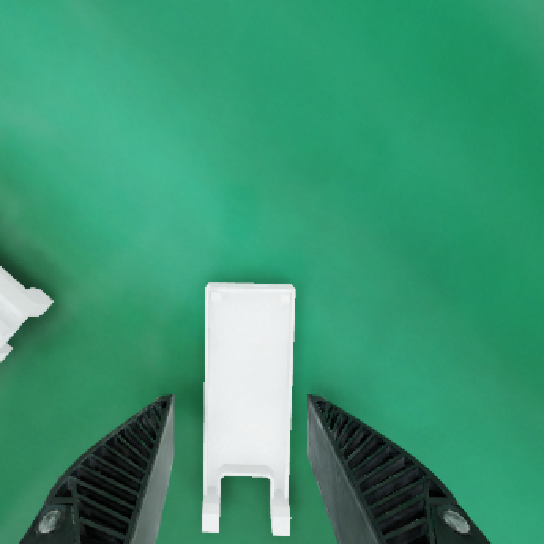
> How far is the point at (141, 330) from me, looking through this camera, in mm?
Approx. 119 millimetres
> distance the cover @ (248, 450) and the point at (450, 475)
Use mm.
Approx. 94 millimetres
> What's the range from the camera to the point at (191, 219), in mm?
Approx. 113 millimetres
> Checking: how far is the cover @ (248, 450) from my camera right now, in mm?
Approx. 136 millimetres
> At what distance from the camera does the point at (450, 475) appear, in mm?
Approx. 156 millimetres
> From the camera, how far is the point at (521, 13), in mm?
Approx. 118 millimetres
> How far does the camera sit from the point at (476, 183), in mm?
Approx. 129 millimetres
